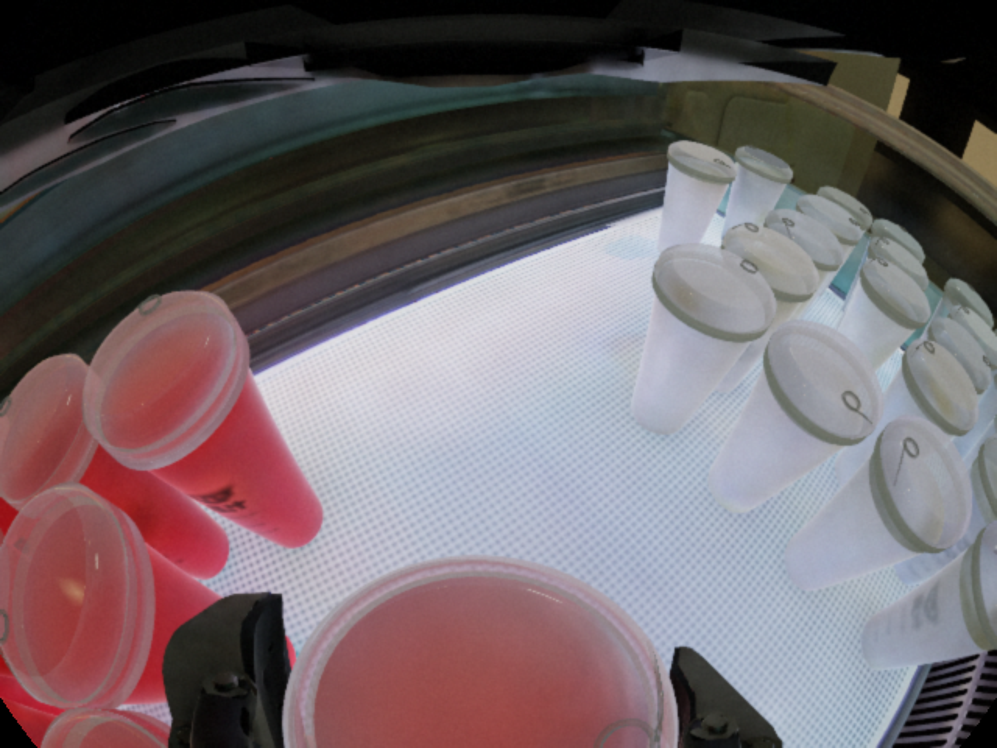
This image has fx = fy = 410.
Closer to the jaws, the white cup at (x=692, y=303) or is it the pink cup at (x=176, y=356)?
the pink cup

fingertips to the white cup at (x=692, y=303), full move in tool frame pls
121 mm to the right, then 138 mm up, then 113 mm forward

